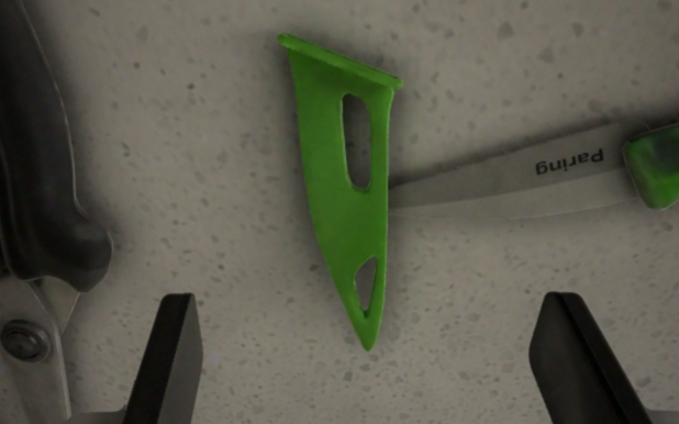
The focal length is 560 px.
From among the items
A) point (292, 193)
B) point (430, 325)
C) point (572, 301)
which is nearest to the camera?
point (572, 301)

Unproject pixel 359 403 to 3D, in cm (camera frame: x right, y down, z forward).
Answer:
(0.8, 7.8, 22.6)

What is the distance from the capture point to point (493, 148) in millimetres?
175

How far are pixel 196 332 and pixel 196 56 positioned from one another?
86 millimetres

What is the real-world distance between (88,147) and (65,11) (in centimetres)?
4.2

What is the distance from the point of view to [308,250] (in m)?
0.193

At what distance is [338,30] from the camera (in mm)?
159

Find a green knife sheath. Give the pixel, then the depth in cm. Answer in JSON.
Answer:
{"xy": [332, 211], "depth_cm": 17.4}

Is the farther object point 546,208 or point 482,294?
point 482,294

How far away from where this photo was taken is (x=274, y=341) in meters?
0.212

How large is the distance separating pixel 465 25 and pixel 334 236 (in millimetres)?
72

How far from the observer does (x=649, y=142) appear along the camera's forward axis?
0.163 meters

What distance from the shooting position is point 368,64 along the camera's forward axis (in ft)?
0.537

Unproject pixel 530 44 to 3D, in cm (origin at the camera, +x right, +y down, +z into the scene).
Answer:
(5.3, -4.7, 16.0)

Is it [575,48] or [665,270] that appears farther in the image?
[665,270]

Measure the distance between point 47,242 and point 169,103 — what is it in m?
0.059

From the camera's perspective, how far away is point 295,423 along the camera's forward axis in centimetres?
23.2

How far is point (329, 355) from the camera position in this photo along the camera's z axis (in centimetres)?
21.5
